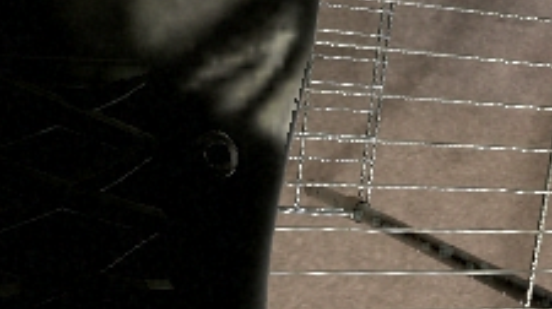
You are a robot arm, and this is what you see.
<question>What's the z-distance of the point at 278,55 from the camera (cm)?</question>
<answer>Roughly 17.6 cm</answer>
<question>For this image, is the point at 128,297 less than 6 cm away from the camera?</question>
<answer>No</answer>
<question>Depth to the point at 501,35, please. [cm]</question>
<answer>Roughly 131.2 cm</answer>
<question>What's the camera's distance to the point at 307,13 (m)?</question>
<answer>Roughly 0.184 m</answer>
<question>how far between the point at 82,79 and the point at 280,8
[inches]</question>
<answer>Roughly 2.2 in</answer>
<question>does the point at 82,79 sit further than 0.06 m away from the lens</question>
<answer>Yes</answer>
